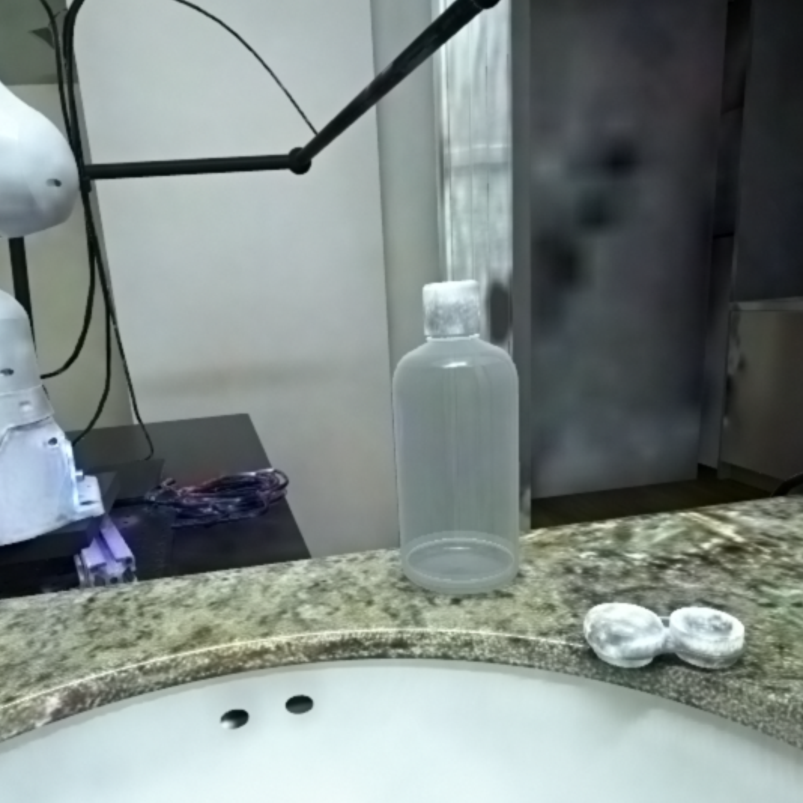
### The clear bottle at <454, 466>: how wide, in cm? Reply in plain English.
To fit around the clear bottle at <454, 466>, the fingers should spread 6.4 cm.

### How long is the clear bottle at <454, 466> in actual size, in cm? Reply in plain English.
The longest side of the clear bottle at <454, 466> is approximately 13.5 cm.

